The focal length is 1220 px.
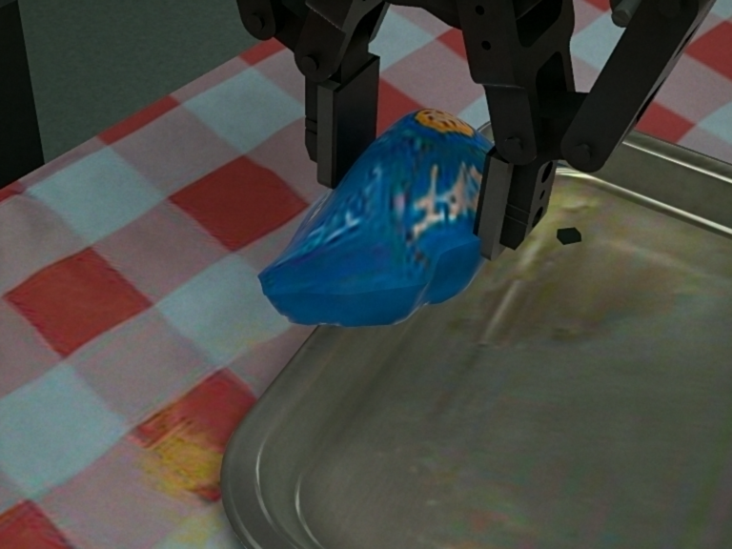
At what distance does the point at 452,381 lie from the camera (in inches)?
17.13

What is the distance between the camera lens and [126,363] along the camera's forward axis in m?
0.43

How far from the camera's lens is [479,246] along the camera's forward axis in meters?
0.34

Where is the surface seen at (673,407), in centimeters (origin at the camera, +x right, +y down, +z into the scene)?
(10.9, 4.7, 43.3)

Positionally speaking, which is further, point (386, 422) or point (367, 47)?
point (386, 422)

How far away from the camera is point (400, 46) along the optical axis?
0.58 metres

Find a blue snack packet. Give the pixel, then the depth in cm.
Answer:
[384, 246], 33.3 cm

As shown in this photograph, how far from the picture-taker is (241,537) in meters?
0.36

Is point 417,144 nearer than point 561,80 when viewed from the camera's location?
No

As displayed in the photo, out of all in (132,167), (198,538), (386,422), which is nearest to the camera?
(198,538)

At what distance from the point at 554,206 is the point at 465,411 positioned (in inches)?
4.65

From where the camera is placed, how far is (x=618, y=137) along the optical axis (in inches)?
11.42

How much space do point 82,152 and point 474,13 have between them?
0.27 m

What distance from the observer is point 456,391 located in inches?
17.01

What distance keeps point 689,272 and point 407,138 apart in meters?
0.18

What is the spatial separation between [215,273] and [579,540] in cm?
17.1

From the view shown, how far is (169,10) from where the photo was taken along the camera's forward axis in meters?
1.91

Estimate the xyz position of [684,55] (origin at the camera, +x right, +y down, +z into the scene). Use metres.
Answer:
(0.154, -0.106, 0.591)
